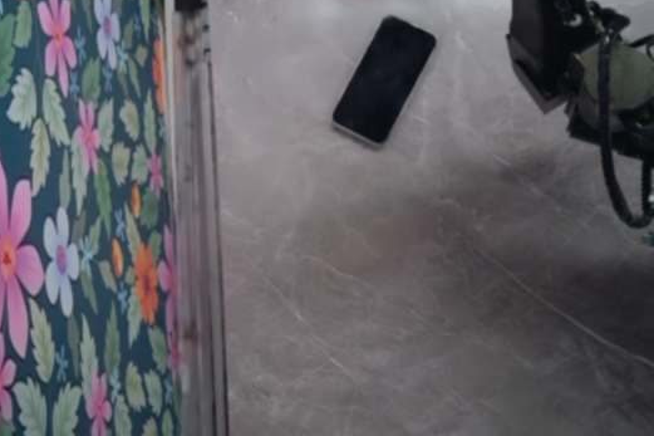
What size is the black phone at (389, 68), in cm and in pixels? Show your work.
True size ≈ 14.9 cm
Opposite edges: (355, 135), (414, 23)
Size in the image = √((414 - 355)² + (135 - 23)²) = 127 px
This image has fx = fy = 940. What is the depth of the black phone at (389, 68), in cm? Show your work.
Distance from the camera = focal length · true size / size in the image = 940 · 14.9 / 127 = 110.3 cm
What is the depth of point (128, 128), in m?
1.023
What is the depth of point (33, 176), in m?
0.716
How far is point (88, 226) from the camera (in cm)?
85.0
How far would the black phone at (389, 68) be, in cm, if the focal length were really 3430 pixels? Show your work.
Distance from the camera = focal length · true size / size in the image = 3430 · 14.9 / 127 = 402.4 cm
